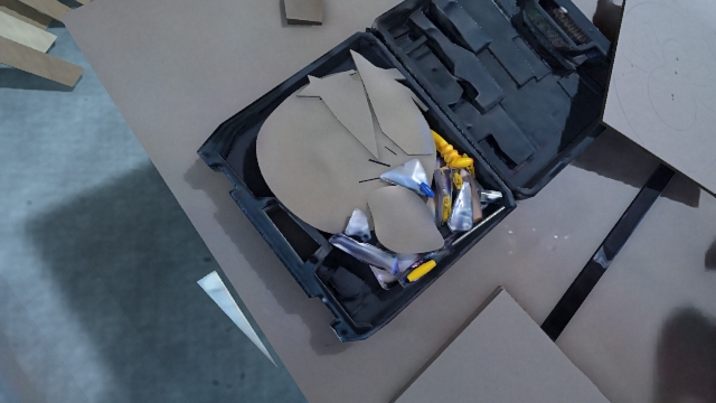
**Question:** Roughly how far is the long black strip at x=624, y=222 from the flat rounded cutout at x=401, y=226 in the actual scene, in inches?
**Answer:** 14.8 inches.

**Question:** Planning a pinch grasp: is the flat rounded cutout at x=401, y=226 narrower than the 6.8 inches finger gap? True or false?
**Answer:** True.

